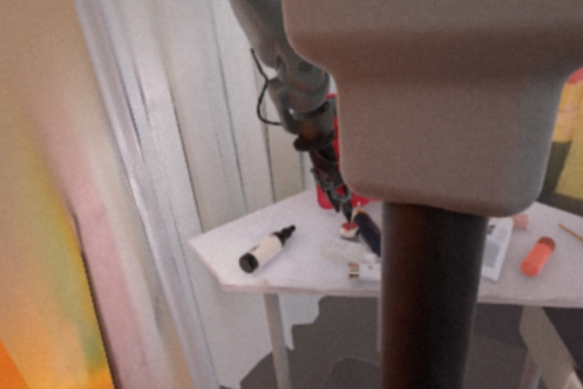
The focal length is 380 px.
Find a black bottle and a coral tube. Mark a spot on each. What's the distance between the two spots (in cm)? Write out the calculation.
Black bottle: at (249, 267), depth ≈ 73.9 cm
Coral tube: at (543, 250), depth ≈ 69.8 cm
Difference across the image ≈ 55.3 cm
Depth difference = 73.9 - 69.8 = 4.1 cm
Distance = √(difference across the image² + depth difference²) = √(55.3² + 4.1²) = 55.5 cm
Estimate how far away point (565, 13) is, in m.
0.261
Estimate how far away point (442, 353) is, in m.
0.501
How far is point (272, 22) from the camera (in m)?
0.615
